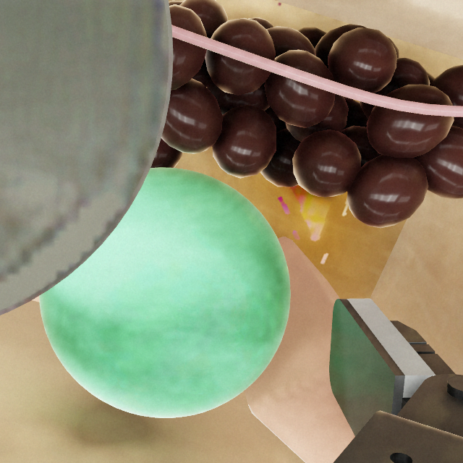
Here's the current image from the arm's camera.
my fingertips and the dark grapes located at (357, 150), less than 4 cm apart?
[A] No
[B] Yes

[A] No

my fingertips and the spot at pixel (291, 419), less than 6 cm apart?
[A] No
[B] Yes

[B] Yes

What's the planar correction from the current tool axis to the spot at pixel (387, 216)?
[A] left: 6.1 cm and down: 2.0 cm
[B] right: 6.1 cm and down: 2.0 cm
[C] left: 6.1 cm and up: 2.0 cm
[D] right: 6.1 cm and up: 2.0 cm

[D] right: 6.1 cm and up: 2.0 cm

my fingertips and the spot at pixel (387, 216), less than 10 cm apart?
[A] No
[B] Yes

[B] Yes

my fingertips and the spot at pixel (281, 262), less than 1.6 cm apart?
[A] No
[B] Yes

[A] No

